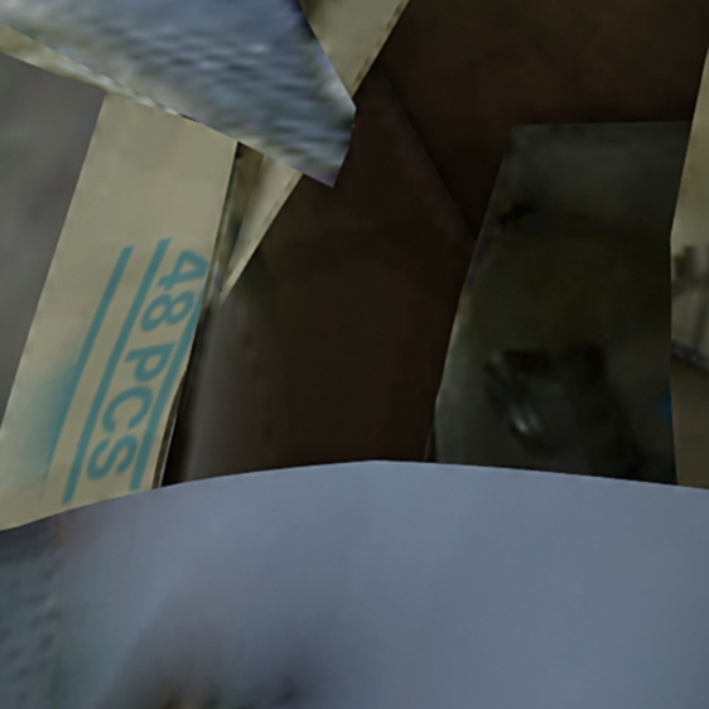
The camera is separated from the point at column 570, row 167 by 58 inches.
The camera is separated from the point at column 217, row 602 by 35 inches.
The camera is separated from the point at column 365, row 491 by 35 inches.
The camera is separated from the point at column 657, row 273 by 56 inches.
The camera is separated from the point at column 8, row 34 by 47 inches.
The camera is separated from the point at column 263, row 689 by 34 inches.
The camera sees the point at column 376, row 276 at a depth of 62 inches.
